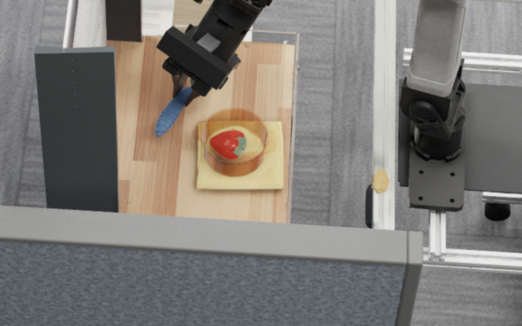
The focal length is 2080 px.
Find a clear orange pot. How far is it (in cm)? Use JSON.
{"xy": [230, 168], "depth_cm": 262.6}
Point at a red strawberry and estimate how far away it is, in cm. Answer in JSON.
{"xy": [234, 150], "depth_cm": 263.2}
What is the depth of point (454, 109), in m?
2.617
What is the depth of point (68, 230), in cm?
232.6
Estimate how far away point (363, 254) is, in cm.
232.4
